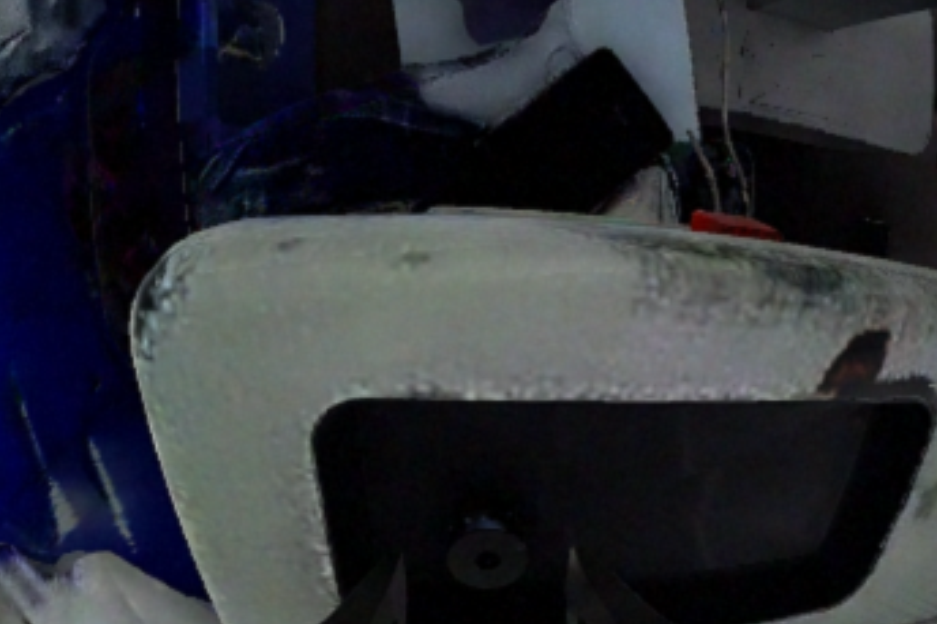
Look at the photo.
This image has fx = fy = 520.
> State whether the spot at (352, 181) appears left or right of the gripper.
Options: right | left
left
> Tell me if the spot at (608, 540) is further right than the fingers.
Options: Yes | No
Yes
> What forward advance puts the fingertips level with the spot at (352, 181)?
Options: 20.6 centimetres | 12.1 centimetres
20.6 centimetres
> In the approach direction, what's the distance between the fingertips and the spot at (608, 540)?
1.2 centimetres
